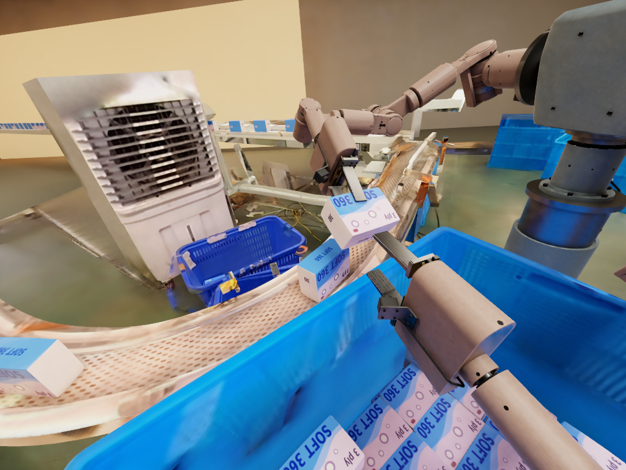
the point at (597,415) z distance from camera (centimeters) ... 49.6
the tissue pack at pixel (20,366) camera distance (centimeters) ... 40.2
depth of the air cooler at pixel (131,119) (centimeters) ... 131.2
